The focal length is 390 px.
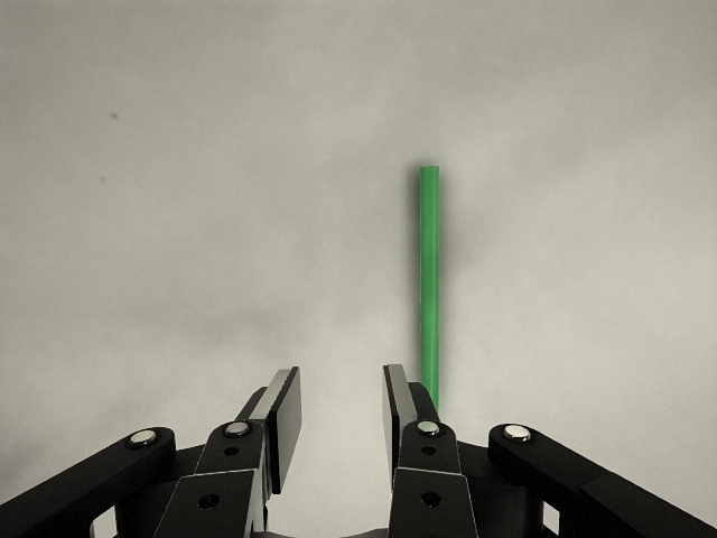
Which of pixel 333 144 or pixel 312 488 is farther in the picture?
pixel 312 488

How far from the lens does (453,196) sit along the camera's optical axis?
16.8 centimetres

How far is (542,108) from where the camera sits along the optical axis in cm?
16.2

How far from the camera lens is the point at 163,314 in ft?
0.580

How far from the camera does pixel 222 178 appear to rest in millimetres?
168

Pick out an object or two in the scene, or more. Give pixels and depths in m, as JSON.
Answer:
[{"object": "green stick", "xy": [430, 379], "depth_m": 0.171}]

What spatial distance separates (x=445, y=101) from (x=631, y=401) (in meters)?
0.162

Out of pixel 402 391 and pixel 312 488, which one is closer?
pixel 402 391

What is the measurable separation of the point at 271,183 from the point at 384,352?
0.091m

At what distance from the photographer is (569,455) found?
0.076 metres

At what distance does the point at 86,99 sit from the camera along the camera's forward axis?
164mm

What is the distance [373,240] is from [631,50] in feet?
0.431

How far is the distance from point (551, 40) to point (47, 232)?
232 millimetres

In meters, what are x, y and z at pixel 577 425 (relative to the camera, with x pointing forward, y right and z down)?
(0.182, 0.103, 0.074)

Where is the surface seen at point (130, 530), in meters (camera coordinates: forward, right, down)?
(0.078, -0.046, 0.053)

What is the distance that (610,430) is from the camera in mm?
182

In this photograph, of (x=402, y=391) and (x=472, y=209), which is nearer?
(x=402, y=391)

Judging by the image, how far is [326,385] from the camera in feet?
0.592
